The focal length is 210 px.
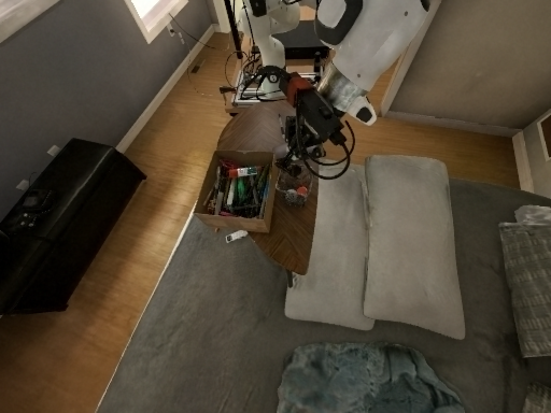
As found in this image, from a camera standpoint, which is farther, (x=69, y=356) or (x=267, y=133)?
(x=69, y=356)

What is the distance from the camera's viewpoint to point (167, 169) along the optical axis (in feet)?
6.632

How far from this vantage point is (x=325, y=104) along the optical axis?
35.9 centimetres

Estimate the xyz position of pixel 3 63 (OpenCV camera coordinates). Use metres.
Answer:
(-1.647, -0.865, 1.287)

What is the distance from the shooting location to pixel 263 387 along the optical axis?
878 mm

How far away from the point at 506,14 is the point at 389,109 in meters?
0.832

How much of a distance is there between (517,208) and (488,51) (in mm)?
1114

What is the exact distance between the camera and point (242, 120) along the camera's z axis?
2.936 feet

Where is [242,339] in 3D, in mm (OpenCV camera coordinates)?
(-148, 597, 954)

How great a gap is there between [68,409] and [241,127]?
195.5 cm

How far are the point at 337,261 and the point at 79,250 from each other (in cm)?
180.6

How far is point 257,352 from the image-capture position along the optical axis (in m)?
0.929

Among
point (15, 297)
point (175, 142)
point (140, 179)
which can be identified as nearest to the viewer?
point (15, 297)

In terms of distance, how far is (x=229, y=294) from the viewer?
103.9cm

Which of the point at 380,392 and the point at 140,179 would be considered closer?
the point at 380,392

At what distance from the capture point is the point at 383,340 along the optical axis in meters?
0.909

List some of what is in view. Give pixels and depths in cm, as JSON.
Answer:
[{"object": "grey pillow", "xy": [399, 228], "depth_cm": 85.3}, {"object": "brown cardboard box", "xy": [238, 224], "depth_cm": 61.9}]

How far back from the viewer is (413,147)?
6.276 feet
